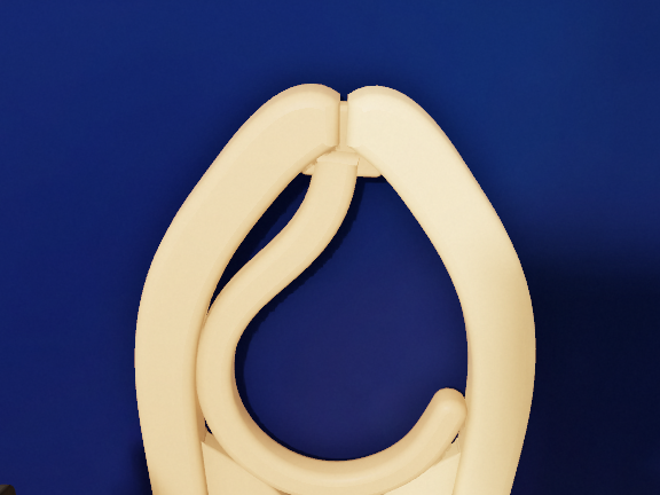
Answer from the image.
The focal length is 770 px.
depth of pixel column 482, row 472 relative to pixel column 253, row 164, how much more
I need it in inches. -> That's about 0.9 inches.
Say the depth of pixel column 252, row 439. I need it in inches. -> Close to 5.6 inches.
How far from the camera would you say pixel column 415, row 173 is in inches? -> Somewhere near 4.6 inches.
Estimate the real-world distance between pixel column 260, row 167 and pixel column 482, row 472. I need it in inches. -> About 2.8 inches, straight-line.
